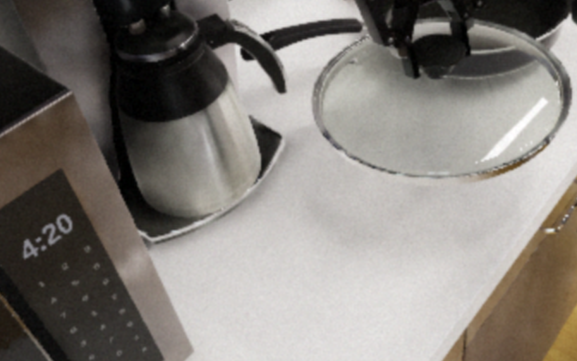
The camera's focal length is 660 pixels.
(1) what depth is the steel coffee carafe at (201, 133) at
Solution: ~680 millimetres
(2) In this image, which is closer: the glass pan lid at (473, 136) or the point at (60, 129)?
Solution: the point at (60, 129)
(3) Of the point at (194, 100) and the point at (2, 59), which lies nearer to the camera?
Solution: the point at (2, 59)
